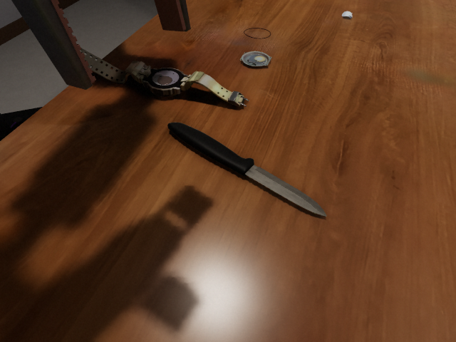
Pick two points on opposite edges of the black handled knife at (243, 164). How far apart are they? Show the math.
True span ≈ 18.9 cm
Edges: (168, 124), (320, 206)
Apparent span = √((320 - 168)² + (206 - 124)²) = 173 px
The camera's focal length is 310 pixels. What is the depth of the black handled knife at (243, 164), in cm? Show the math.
Depth = focal length · true span / apparent span = 310 · 18.9 / 173 = 33.9 cm
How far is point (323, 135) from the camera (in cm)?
36.2
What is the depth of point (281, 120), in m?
0.379
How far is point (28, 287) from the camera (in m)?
0.243
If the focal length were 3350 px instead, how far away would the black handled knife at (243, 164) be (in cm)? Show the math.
Depth = focal length · true span / apparent span = 3350 · 18.9 / 173 = 366.0 cm
